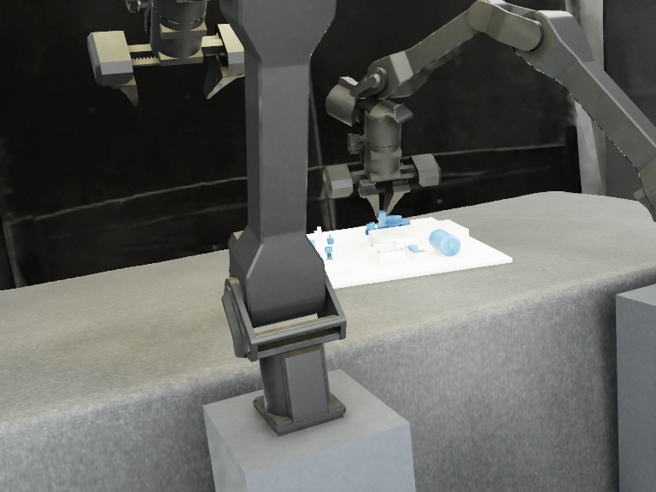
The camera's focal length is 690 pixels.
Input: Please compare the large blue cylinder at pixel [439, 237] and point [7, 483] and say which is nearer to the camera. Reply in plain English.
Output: That would be point [7, 483].
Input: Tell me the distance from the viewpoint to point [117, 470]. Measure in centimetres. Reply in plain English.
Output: It's roughly 67.6 centimeters from the lens.
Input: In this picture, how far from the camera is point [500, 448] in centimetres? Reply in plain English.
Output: Roughly 84.1 centimeters.
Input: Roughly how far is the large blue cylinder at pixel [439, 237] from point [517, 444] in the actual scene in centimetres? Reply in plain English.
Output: About 33.5 centimeters.
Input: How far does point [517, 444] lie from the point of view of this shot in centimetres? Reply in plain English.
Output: 84.9 centimeters.
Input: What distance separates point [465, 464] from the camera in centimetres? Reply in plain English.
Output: Somewhere near 82.5 centimeters.
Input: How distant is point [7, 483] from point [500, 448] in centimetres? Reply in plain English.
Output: Just about 54.3 centimeters.
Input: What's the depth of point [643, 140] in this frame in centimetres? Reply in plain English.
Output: It's about 78.0 centimeters away.
